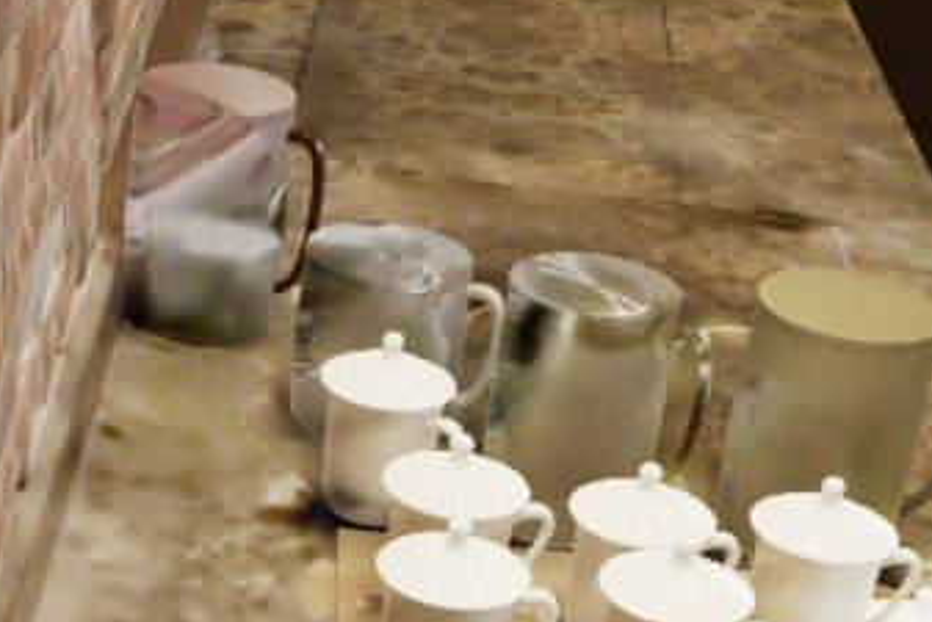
The range from the camera to the grey jug at (183, 111) is 2.04 m.
The longest visible dimension of the grey jug at (183, 111) is 0.23 m.
The real width of the grey jug at (183, 111) is roughly 0.15 m.
